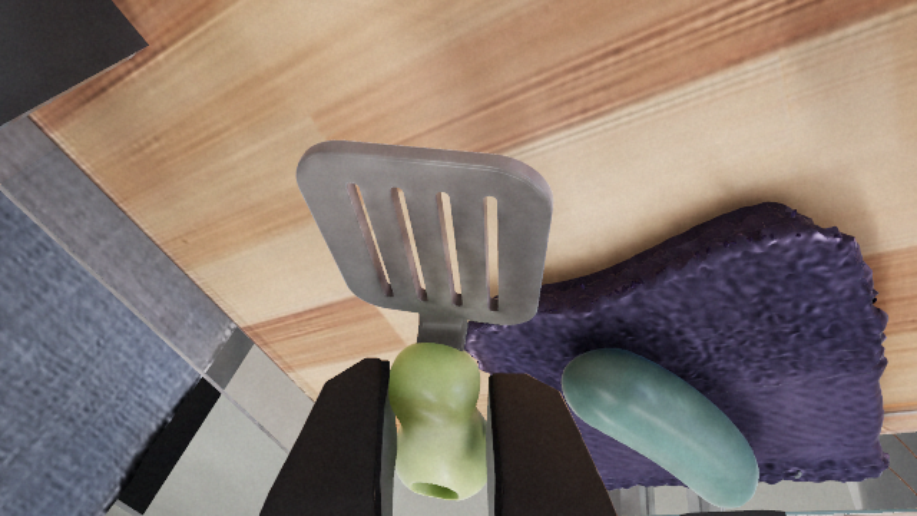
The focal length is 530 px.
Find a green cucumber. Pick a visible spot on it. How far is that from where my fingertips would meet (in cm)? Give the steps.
Where the fingertips would meet: at (441, 399), depth: about 10.6 cm
Green cucumber: at (662, 407), depth: about 13.7 cm
Ahead = object depth - fingertip depth = 13.7 - 10.6 = 3.1 cm
Right of the fingertips: about 5.6 cm
Down from the fingertips: about 1.0 cm
Total distance = sqrt(ahead^2 + right^2 + down^2) = sqrt(3.1^2 + 5.6^2 + 1.0^2) = 6.5 cm
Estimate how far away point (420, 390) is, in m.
0.091
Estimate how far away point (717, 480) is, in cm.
14.7
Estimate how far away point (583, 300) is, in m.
0.146
